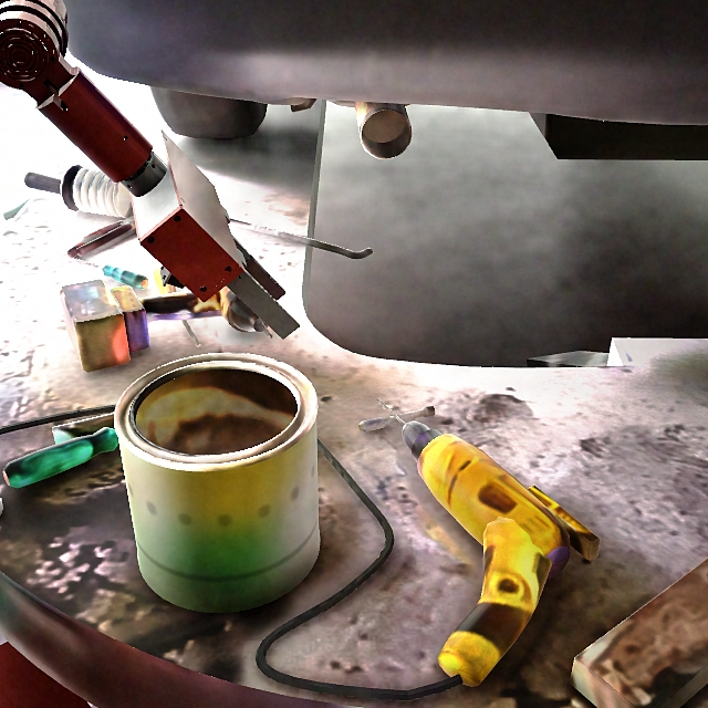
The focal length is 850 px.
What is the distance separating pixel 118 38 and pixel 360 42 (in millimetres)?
230

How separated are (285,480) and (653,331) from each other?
1.740m

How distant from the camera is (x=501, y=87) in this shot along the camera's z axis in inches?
28.19

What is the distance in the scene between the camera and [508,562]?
2.231 feet

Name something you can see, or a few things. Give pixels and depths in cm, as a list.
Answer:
- yellow drill (537, 540): 69.2 cm
- open round container (224, 476): 62.3 cm
- teal handled screwdriver (133, 281): 118.3 cm

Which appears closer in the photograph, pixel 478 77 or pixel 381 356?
pixel 478 77

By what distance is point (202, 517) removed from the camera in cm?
64.2

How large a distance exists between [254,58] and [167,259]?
217mm

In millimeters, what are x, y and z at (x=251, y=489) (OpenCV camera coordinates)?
(-77, 102, 638)

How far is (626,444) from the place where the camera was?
895mm

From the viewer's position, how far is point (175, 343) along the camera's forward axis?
1070mm

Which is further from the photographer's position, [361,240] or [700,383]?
[361,240]

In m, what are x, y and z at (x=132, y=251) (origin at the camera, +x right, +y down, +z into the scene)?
(-0.342, -0.158, 1.309)

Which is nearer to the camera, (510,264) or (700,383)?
(700,383)

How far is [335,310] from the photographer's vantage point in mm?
2271

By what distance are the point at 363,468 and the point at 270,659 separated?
0.246 meters

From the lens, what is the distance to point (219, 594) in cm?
68.4

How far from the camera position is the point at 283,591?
2.325ft
